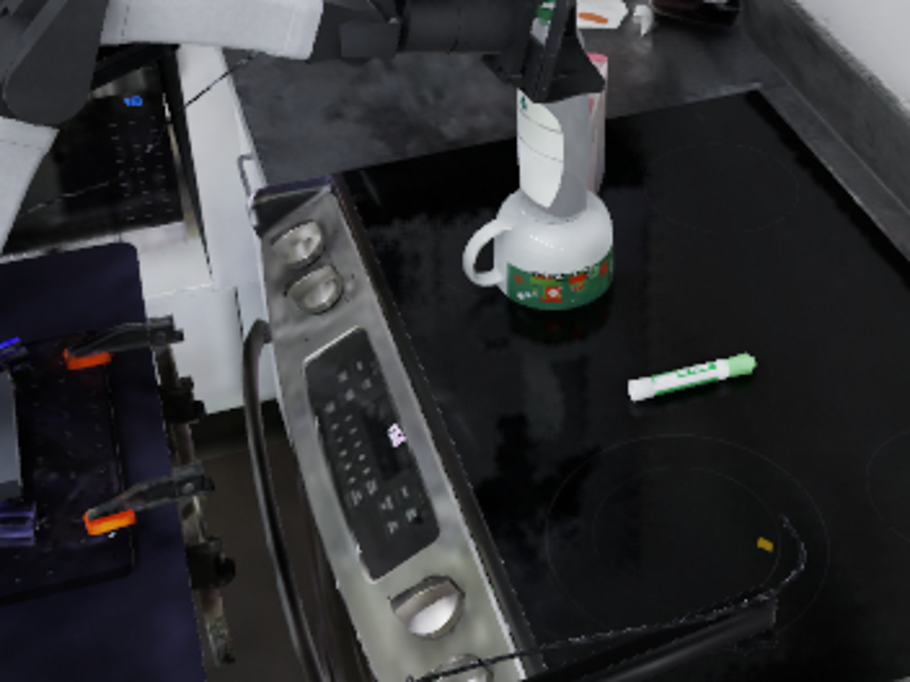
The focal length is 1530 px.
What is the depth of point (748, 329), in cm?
147.6
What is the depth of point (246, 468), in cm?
260.3
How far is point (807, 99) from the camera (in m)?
1.812
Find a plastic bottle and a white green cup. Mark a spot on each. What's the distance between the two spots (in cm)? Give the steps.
Plastic bottle: pixel (554, 143), depth ≈ 143.0 cm
White green cup: pixel (533, 277), depth ≈ 148.6 cm
Gap across the image ≈ 13.1 cm
Depth gap = 148.6 - 143.0 = 5.6 cm
Total distance = √(gap across the image² + depth gap²) = √(13.1² + 5.6²) = 14.2 cm
